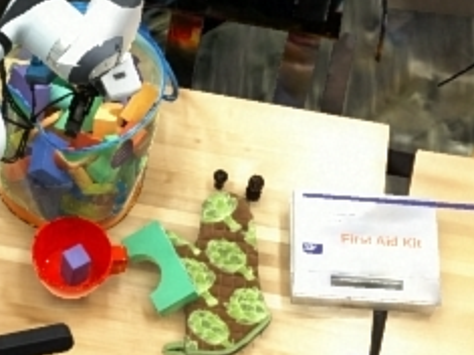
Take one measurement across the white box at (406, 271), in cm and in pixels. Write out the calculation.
Physical size: about 20.5 cm
Edges: (404, 312), (411, 197)
Apparent size = sqrt((411 - 404)^2 + (312 - 197)^2) = 115 px
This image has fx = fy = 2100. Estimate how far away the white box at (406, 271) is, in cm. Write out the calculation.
Depth = focal length * physical size / apparent size = 2100 * 20.5 / 115 = 374.3 cm
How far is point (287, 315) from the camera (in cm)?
362.9
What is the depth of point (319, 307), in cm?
364.1
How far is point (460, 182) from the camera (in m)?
3.800
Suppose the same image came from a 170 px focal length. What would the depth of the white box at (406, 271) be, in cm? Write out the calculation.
Depth = focal length * physical size / apparent size = 170 * 20.5 / 115 = 30.3 cm
